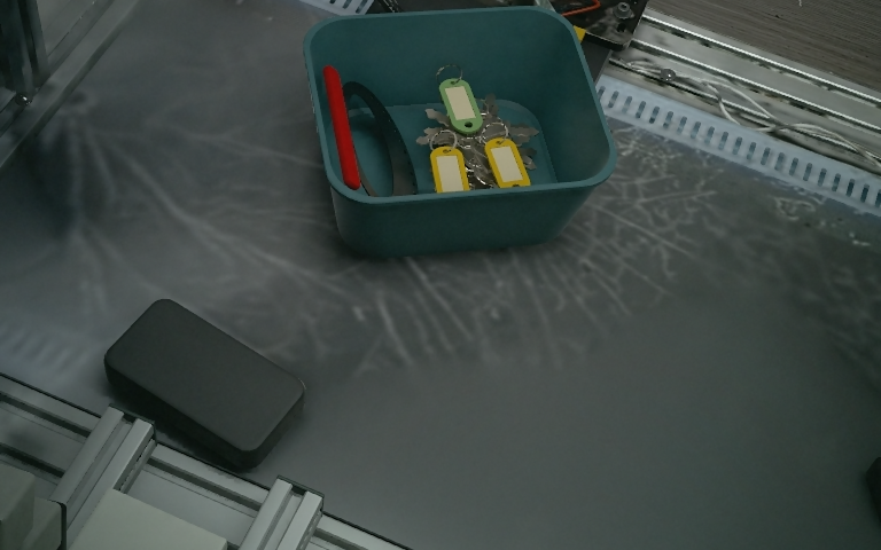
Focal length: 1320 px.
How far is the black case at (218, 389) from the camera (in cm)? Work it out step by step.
Actual size ≈ 11.8 cm
Endpoints: (126, 330), (285, 433)
Size in the image = sqrt((285 - 126)^2 + (433 - 330)^2) = 189 px
Depth = focal length * actual size / size in the image = 1320 * 11.8 / 189 = 82.4 cm
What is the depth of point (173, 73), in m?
0.969
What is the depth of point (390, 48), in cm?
92.8
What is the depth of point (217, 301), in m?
0.860
